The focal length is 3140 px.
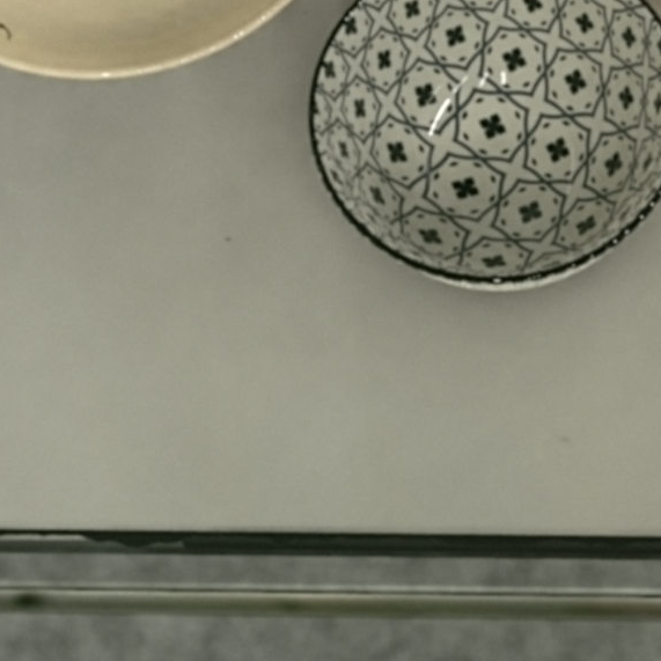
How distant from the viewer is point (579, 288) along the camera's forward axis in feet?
3.275

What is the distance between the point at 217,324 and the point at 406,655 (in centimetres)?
12.6

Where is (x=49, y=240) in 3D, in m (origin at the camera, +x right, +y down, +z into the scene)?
(-0.092, -0.029, 1.021)

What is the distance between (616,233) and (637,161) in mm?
50

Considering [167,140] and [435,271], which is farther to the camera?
[167,140]

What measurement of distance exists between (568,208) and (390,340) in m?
0.070

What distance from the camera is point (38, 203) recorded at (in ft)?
3.367

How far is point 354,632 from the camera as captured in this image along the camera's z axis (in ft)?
3.157

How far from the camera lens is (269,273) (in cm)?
101.0

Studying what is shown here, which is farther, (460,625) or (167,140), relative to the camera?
(167,140)

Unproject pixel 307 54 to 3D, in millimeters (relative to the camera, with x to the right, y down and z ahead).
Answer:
(-8, -91, 1037)

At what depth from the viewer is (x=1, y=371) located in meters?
1.006

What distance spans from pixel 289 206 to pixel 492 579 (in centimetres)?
14.3

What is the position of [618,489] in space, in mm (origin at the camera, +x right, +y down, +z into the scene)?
(89, 49, 973)

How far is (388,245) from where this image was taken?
942 millimetres

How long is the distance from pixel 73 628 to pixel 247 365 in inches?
3.96

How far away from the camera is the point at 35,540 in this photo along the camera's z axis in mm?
989

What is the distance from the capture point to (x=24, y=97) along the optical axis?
1.041m

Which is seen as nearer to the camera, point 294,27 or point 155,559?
point 155,559

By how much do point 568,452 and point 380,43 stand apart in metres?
0.141

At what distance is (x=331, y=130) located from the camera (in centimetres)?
96.9
